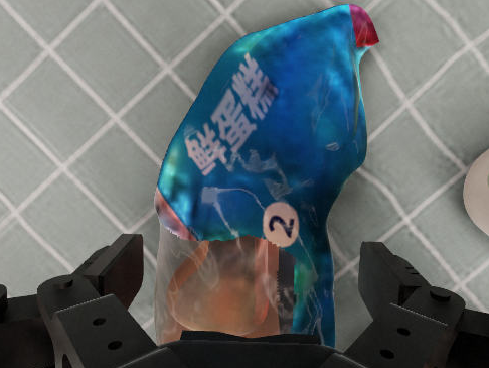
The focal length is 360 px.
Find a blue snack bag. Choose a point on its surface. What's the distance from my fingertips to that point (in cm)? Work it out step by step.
Where the fingertips would meet: at (251, 254), depth ≈ 14.8 cm
Blue snack bag: at (270, 155), depth ≈ 14.2 cm
Ahead = object depth - fingertip depth = 14.2 - 14.8 = -0.6 cm
Right of the fingertips ≈ 0.7 cm
Down from the fingertips ≈ -4.0 cm
Distance = sqrt(ahead^2 + right^2 + down^2) = sqrt((-0.6)^2 + 0.7^2 + (-4.0)^2) = 4.1 cm
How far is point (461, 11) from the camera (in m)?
0.176
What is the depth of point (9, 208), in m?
0.193
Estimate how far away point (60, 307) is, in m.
0.086
